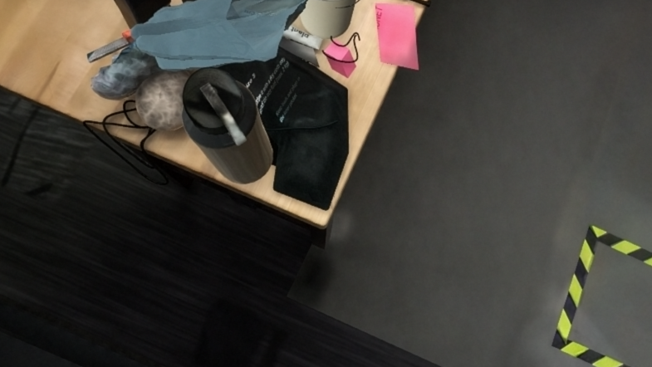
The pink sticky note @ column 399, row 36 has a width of 2.4 in.
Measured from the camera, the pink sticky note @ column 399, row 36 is 29.4 in away.
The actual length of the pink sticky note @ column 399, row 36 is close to 4.1 in.
